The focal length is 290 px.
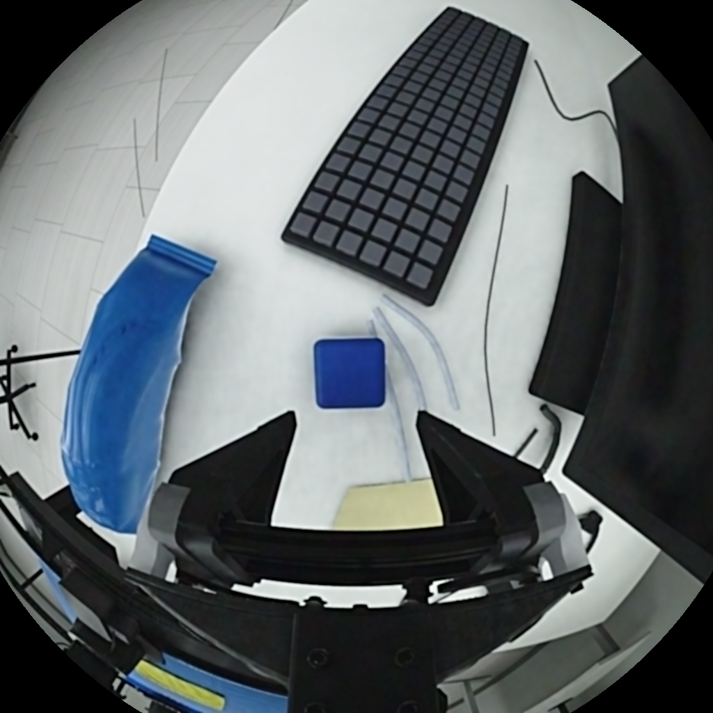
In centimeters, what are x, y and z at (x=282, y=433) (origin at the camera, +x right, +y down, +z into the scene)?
(-3.6, 3.7, 13.3)

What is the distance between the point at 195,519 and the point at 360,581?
6.3 centimetres

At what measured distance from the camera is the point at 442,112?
0.17m

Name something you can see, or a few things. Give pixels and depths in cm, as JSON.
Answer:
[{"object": "blue cube", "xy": [348, 382], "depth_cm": 17.7}, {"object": "blue bag", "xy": [118, 362], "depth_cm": 13.6}, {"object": "keyboard", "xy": [372, 179], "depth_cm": 18.2}]

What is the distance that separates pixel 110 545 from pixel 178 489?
0.58 metres

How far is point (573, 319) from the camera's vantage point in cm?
19.5

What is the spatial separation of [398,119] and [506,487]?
0.26 m

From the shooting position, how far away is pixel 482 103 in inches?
7.09

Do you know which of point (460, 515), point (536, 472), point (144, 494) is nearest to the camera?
point (536, 472)

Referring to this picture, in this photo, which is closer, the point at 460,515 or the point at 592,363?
the point at 460,515

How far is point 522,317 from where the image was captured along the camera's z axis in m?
0.22

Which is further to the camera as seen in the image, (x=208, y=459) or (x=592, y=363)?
(x=592, y=363)

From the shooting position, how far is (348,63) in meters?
0.19

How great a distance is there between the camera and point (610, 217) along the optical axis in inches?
7.30

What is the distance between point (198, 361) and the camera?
0.713ft

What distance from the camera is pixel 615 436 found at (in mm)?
133

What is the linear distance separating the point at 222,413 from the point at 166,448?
81mm

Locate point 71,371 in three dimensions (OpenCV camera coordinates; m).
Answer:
(-1.435, 0.075, 0.932)
